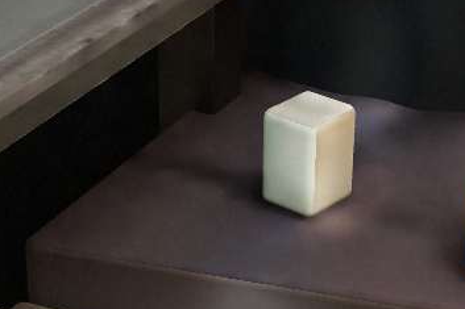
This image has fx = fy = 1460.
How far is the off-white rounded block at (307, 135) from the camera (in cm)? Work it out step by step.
True span ≈ 8.5 cm
Endpoints: (304, 215), (310, 92)
Span in pixels = √((310 − 304)² + (215 − 92)²) = 123 px
Depth = focal length × true span ÷ span in pixels = 1460 × 8.5 ÷ 123 = 100.9 cm
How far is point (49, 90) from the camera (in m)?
0.693
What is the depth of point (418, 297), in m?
0.896
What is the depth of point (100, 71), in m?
0.736
